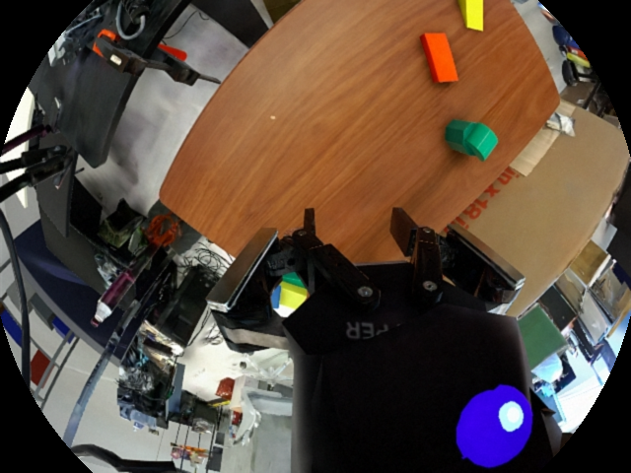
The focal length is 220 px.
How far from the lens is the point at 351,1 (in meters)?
0.14

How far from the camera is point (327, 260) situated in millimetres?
92

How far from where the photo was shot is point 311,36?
17.0cm

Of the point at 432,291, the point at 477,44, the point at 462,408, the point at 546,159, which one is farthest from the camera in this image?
the point at 546,159

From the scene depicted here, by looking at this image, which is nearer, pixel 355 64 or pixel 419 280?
pixel 419 280

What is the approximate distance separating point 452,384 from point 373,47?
27.4cm

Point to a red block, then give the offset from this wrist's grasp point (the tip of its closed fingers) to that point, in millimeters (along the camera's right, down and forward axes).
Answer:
[448,73], offset (118, -165, -1)

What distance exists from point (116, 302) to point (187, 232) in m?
0.50

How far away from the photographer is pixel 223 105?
0.21 m

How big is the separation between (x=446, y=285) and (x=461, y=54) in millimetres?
281

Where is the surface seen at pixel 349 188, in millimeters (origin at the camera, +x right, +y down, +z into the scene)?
(41, -57, 261)

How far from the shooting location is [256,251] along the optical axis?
0.10 m

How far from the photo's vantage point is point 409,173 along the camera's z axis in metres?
0.25

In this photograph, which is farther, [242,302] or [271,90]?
[271,90]

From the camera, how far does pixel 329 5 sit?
148 mm

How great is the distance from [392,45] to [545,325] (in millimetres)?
1252

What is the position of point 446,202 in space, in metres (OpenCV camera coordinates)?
(0.178, -0.046, 0.268)

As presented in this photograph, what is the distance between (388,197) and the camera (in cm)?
26.6
